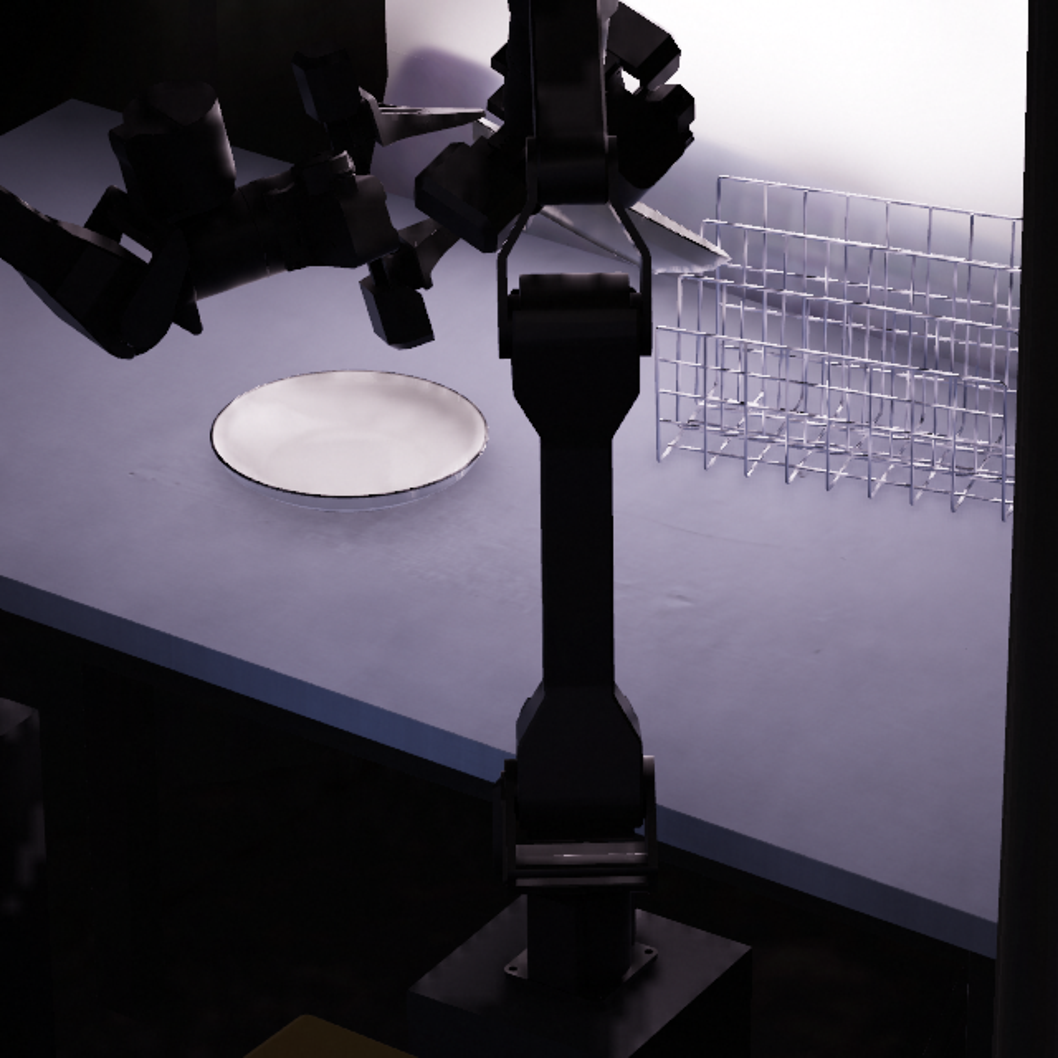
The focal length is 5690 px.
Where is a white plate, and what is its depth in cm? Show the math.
Pixel: (347, 430)
Endpoints: (210, 441), (487, 441)
Apparent size = 487 - 210 = 277 px
Real size ≈ 17.9 cm
Depth = focal length * real size / apparent size = 5690 * 17.9 / 277 = 367.7 cm
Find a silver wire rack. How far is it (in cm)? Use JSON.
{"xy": [934, 463], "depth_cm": 370.3}
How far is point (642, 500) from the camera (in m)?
3.678
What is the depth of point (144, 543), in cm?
361.1
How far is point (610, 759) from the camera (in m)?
3.126
